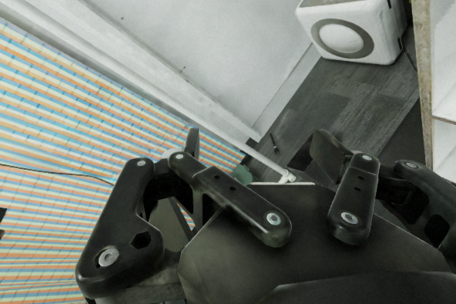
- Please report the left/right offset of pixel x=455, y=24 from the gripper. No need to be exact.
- Right by 21 centimetres.
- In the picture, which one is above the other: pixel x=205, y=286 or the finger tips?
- The finger tips.
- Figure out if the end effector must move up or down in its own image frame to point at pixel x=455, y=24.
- Up.
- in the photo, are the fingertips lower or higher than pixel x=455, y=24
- Lower.
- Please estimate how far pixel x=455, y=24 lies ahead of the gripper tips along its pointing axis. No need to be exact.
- ~8 centimetres.
